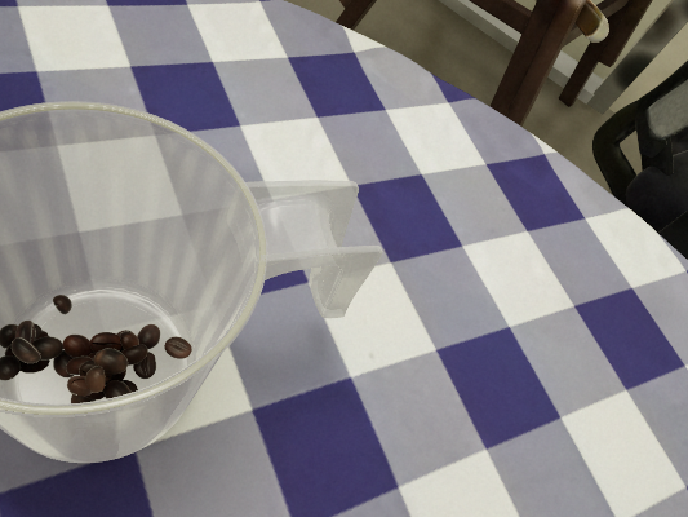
1. How far is the spot at pixel (279,57) beyond the spot at pixel (190,450) as seen from the camera?
about 4.4 in
2. How far away from the viewer does the spot at pixel (107,511) sit?
about 7.2 in
3. I'd like to know which is nearer the camera: the spot at pixel (686,8) or the spot at pixel (643,169).
the spot at pixel (643,169)
4. Need the farther of the spot at pixel (416,73) and the spot at pixel (9,503) from the camera.
the spot at pixel (416,73)
